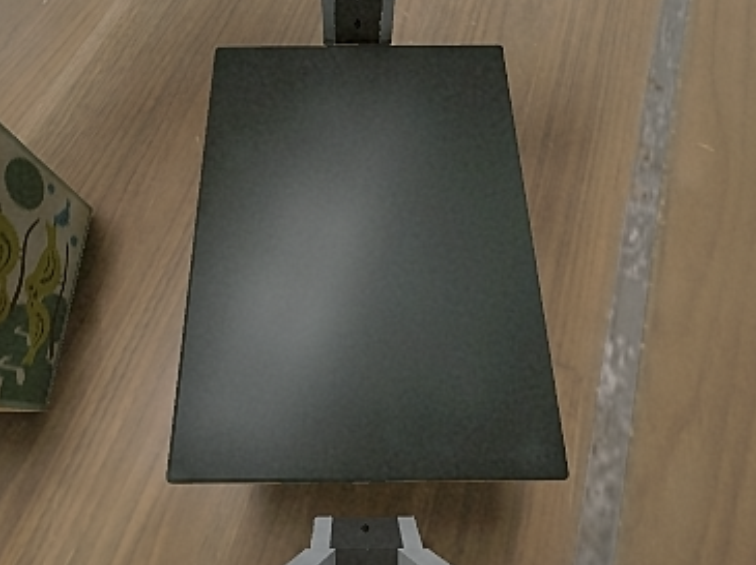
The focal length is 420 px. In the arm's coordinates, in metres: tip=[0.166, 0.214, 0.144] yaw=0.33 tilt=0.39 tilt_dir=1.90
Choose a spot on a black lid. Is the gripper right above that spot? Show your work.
Black lid: at (386, 216)
Going straight down, the gripper lands at: (359, 507)
Gap right in the image ~ 0.008 m
Gap up in the image ~ 0.101 m
Image right, in the arm's axes = (cos(yaw), sin(yaw)) = (cos(0.33), sin(0.33)) = (0.946, 0.324)
Image up, in the arm's axes = (-sin(yaw), cos(yaw)) = (-0.324, 0.946)
Move = gap right * image right + gap up * image up = 0.008 * (0.946, 0.324) + 0.101 * (-0.324, 0.946) = (-0.025, 0.098) m
Goal = tip + move = (0.166, 0.214) + (-0.025, 0.098) = (0.141, 0.312) m
Distance to move = sqrt((-0.025)**2 + 0.098**2) = 0.101 m
Lined up (within 0.02 m)? 0.101 >= 0.02, so no
